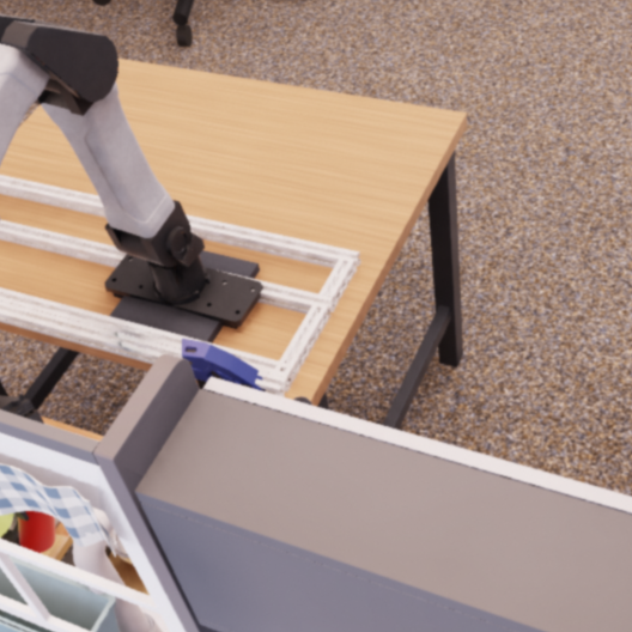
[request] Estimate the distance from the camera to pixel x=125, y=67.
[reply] 1.68 m.
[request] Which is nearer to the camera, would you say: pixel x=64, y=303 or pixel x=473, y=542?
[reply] Pixel x=473, y=542.
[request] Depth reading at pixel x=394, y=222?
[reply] 1.35 m.
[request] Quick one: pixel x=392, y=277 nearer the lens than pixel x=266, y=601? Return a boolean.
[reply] False
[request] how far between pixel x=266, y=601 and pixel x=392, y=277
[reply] 1.50 m.
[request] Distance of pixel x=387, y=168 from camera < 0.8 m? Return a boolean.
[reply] False
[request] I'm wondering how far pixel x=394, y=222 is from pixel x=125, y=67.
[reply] 0.60 m.
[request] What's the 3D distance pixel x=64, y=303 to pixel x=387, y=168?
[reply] 0.47 m.
